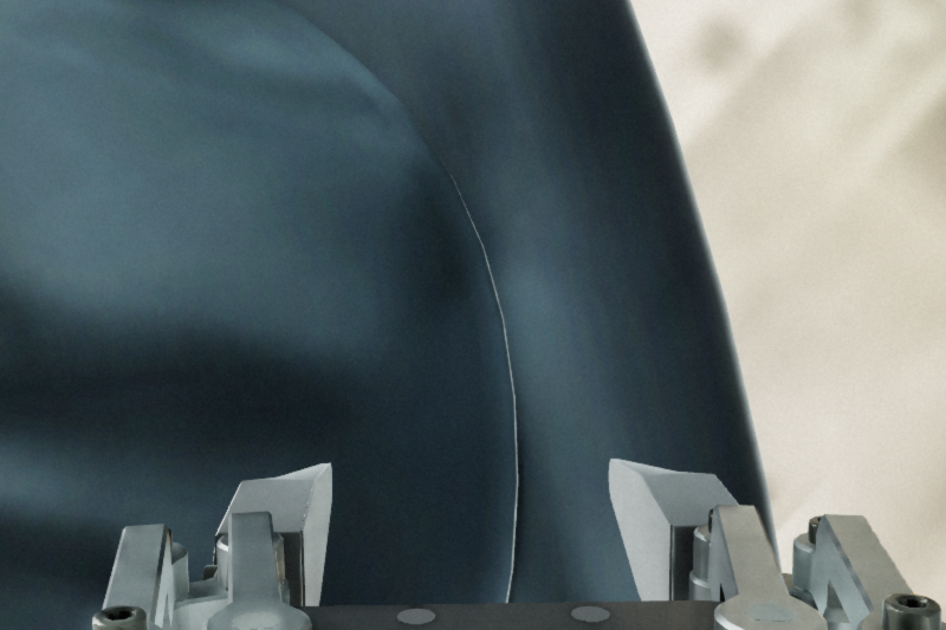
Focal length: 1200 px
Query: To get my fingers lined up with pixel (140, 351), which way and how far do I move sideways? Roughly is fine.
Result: left 8cm
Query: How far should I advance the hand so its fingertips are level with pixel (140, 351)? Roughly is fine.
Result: about 6cm
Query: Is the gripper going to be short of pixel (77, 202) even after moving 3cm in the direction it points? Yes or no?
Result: yes
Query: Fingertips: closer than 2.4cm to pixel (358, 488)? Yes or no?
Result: no
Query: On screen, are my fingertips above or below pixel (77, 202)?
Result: below
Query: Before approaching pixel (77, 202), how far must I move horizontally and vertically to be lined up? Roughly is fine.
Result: left 9cm, up 5cm
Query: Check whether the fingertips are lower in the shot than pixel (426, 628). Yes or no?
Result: no
